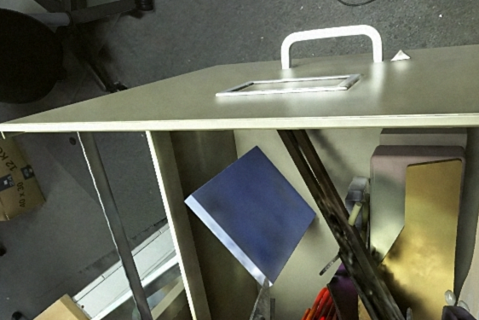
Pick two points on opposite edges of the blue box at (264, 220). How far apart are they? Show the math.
True size ≈ 12.5 cm
Edges: (220, 172), (293, 252)
Size in the image = √((293 − 220)² + (252 − 172)²) = 108 px
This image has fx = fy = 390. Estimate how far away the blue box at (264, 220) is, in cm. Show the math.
Distance from the camera = focal length × true size / size in the image = 390 × 12.5 / 108 = 45.1 cm
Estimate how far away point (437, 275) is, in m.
0.38
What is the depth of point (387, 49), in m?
1.33
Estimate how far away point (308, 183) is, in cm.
44.4
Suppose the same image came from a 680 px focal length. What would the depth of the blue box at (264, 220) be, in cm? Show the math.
Distance from the camera = focal length × true size / size in the image = 680 × 12.5 / 108 = 78.7 cm
